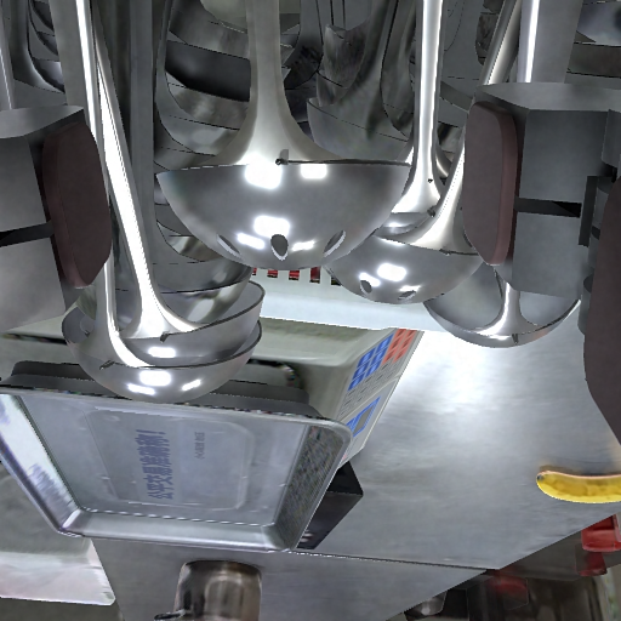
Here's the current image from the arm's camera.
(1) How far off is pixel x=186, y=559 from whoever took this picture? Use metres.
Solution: 1.376 metres
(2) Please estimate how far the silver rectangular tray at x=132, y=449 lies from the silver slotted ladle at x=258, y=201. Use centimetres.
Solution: 38.4 centimetres
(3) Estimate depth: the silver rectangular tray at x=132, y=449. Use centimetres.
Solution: 48.4 centimetres
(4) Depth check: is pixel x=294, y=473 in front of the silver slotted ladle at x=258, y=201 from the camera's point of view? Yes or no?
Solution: No
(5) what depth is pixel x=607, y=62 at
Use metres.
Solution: 0.190 metres
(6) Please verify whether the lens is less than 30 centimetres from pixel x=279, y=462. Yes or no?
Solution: No
